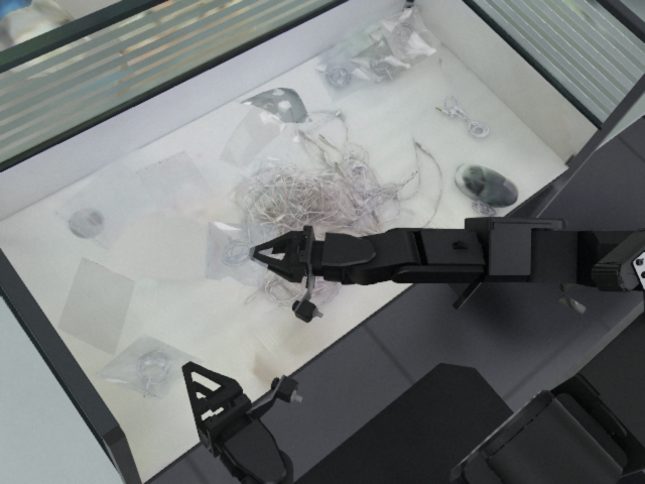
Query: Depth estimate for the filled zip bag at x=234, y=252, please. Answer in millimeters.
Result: 1149
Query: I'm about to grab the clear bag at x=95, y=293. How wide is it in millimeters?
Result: 101
